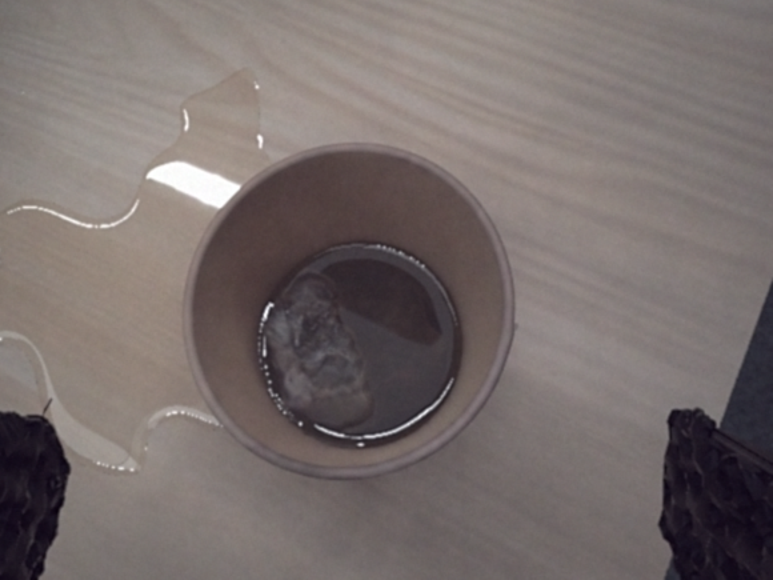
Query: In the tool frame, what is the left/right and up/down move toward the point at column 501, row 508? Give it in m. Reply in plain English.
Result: 0.045 metres to the right and 0.089 metres down, roughly.
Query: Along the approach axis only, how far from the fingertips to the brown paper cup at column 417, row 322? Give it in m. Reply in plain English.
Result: It's 0.085 metres.
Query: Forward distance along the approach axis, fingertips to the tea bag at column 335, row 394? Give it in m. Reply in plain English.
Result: 0.071 metres.
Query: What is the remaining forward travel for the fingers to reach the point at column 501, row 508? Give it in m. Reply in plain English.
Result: About 0.070 metres.
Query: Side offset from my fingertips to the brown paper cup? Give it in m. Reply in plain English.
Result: About 0.018 metres to the right, I think.
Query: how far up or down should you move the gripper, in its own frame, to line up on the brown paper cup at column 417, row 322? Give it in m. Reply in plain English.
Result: The gripper's vertical error to the brown paper cup at column 417, row 322, expressed in its own frame, is 0.031 metres down.
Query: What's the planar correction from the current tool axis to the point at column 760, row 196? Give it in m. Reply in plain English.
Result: Aligning the claw with the point at column 760, row 196 in the tool frame takes 0.138 metres to the right and 0.011 metres down.
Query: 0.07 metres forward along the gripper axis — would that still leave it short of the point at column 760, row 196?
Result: yes
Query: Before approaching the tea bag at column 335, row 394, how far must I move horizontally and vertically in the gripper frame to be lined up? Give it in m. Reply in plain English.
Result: The sideways and vertical offset from the gripper's axis to the tea bag at column 335, row 394 is 0.006 metres to the left and 0.046 metres down.
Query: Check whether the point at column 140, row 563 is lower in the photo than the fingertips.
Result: Yes.
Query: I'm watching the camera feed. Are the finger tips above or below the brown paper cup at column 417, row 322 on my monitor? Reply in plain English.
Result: The finger tips appear below the brown paper cup at column 417, row 322 in the image.
